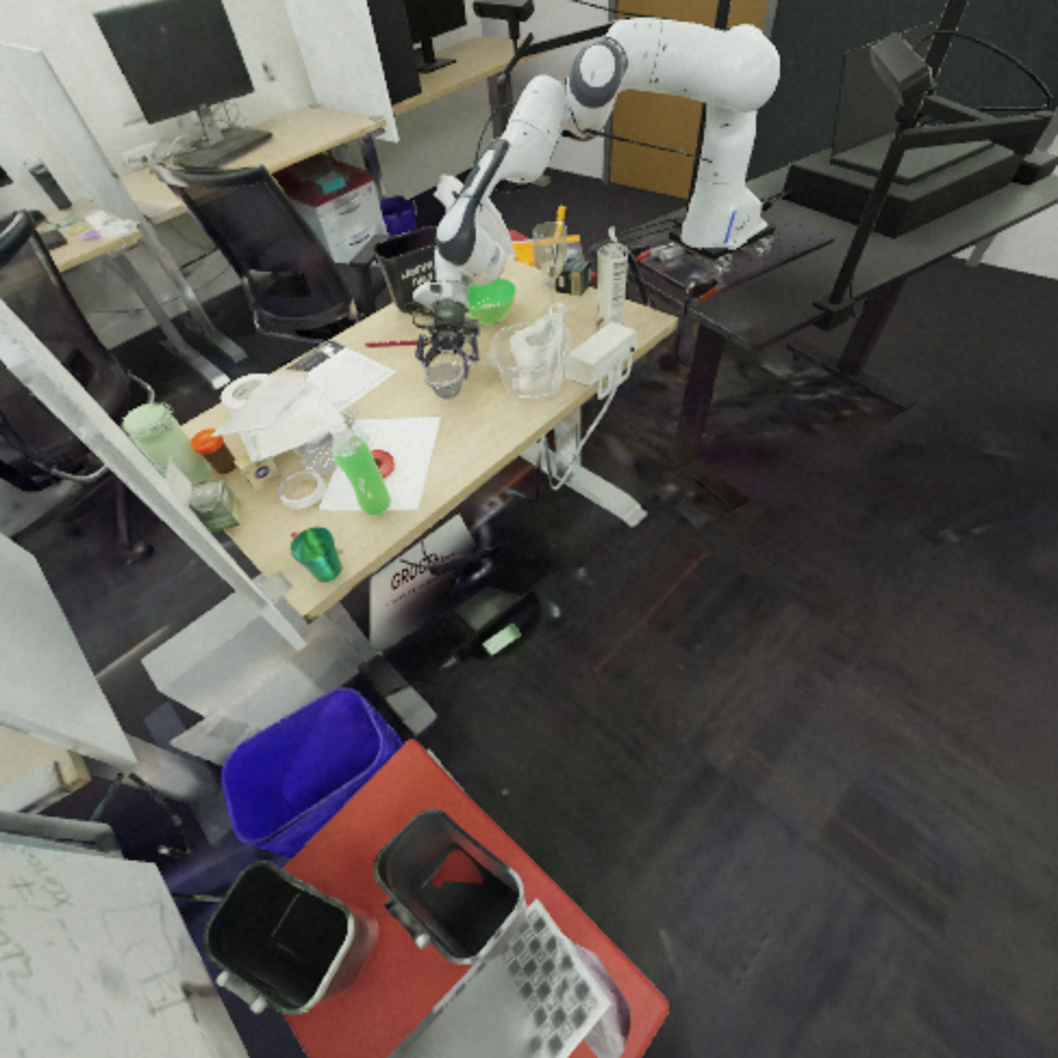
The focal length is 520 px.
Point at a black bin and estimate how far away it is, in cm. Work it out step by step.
Location: (320, 937)
Edge pixels: (215, 911), (353, 985)
Apparent size = √((353 - 215)² + (985 - 911)²) = 157 px
Real size ≈ 22.0 cm
Depth = focal length × real size / apparent size = 520 × 22.0 / 157 = 72.9 cm
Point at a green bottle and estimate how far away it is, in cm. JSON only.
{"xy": [376, 500], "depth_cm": 102.0}
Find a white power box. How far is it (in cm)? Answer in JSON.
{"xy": [583, 370], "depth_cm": 119.1}
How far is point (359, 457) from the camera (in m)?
0.93
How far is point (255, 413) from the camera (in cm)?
112.8
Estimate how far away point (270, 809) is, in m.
1.08
